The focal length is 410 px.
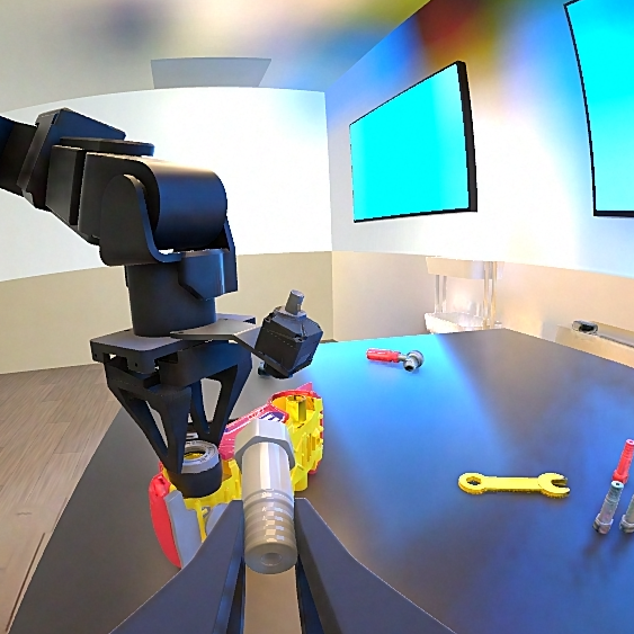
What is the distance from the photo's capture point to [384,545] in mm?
319

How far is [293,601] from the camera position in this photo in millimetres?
254

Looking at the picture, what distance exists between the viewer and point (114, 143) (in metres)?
0.233

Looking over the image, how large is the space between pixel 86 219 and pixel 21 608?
314mm

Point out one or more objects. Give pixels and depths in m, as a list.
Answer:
- pale rack (494,269): 1.736 m
- black wheel (198,483): 0.259 m
- white bolt (261,476): 0.106 m
- yellow toy wrench (542,481): 0.388 m

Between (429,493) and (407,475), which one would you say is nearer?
(429,493)

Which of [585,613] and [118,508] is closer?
[585,613]

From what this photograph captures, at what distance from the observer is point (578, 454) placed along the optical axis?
0.447 m

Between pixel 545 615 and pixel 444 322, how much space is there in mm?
1765

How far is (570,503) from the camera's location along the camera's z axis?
0.348m

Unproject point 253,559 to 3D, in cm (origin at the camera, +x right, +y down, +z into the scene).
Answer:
(-1.4, 5.8, 8.5)

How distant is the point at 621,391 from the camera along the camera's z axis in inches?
25.71

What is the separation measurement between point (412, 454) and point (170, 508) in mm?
332

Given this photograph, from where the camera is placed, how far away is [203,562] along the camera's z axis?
0.198ft

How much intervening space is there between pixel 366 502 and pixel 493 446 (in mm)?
216

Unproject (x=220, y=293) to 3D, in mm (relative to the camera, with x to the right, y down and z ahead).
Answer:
(-60, -15, 247)

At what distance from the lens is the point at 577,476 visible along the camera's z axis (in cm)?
39.6

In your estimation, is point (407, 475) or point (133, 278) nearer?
point (133, 278)
